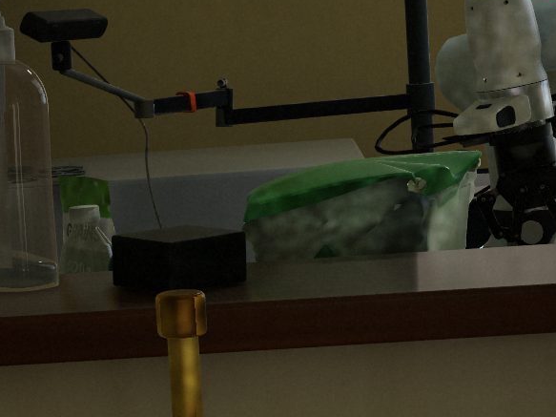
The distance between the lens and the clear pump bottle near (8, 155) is 6.2 ft.
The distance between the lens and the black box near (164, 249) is 6.0 ft.
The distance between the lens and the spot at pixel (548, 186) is 8.7 ft.
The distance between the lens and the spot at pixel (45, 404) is 6.0 ft.
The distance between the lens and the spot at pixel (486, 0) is 8.5 ft.
